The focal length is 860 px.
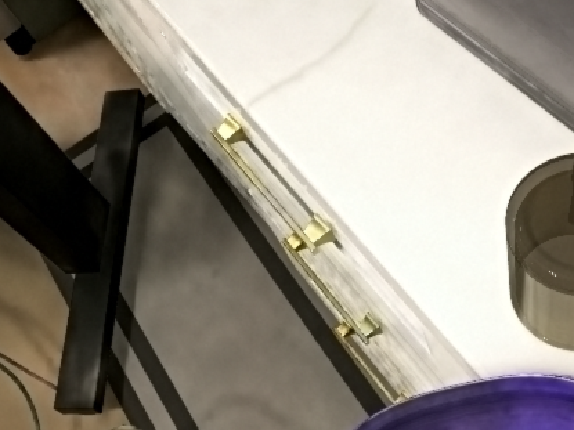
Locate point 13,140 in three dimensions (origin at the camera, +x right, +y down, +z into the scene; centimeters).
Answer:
(-39.9, -10.9, 126.8)

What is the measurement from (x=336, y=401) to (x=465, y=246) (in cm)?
97.4

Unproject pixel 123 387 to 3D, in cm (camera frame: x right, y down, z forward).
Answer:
(-28.6, 30.4, 151.9)

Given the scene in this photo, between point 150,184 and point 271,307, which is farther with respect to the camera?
point 150,184

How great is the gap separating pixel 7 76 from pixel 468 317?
5.530 ft

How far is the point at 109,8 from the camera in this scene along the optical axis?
49.69 inches

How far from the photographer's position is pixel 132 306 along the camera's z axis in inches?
62.54

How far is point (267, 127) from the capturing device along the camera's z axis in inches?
21.71

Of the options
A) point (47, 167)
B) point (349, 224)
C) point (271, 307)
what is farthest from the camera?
point (271, 307)

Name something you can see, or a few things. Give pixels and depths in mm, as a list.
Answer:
- amber mug (562, 216): 383 mm

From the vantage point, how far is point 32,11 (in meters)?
1.88

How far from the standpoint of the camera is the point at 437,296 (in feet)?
1.55

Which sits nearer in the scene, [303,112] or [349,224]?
[349,224]

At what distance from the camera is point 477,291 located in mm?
467

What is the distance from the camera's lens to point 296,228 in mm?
678

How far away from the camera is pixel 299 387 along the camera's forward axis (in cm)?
143.7

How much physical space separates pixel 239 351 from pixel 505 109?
41.23 inches

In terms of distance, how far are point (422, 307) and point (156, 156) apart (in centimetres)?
131.0
